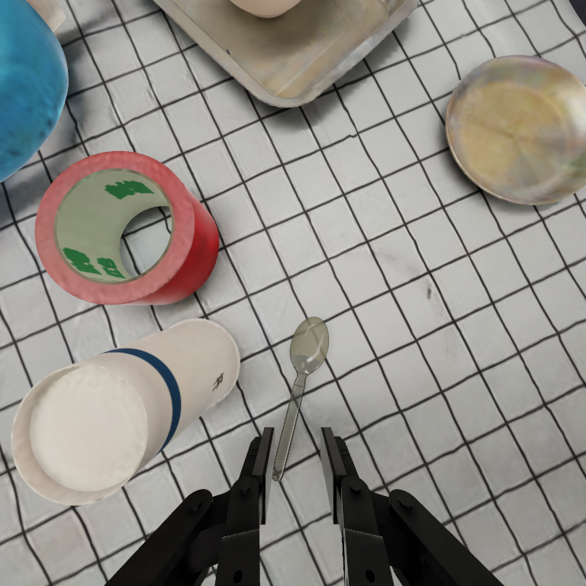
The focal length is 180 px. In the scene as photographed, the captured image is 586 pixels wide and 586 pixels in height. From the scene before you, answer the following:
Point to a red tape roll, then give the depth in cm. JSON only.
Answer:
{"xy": [83, 268], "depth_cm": 12.0}

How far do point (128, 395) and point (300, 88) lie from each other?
0.830 feet

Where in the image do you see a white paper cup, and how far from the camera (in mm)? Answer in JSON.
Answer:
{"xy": [90, 455], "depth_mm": 73}

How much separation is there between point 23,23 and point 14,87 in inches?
1.76

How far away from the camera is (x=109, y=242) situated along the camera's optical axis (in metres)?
0.149

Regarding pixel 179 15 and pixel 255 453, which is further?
pixel 179 15

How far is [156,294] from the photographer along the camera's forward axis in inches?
4.68

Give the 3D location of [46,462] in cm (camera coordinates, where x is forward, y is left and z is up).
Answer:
(7.3, 9.8, -6.7)

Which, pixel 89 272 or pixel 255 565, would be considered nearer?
pixel 255 565

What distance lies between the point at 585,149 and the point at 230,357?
35.1cm

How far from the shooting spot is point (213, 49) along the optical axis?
15.1cm

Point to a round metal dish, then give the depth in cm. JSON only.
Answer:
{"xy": [534, 140], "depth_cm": 16.6}

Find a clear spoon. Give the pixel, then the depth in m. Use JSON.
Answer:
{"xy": [307, 361], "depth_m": 0.150}

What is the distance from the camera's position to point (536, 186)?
164 millimetres

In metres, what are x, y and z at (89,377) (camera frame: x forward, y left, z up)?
(0.075, 0.083, -0.034)

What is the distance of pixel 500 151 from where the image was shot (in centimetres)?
16.5

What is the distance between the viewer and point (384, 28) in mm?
153

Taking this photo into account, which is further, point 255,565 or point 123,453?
point 123,453

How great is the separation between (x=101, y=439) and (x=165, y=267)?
0.085 m

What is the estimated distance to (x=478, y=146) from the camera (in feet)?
0.543

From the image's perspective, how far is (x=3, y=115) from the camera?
12.4 cm
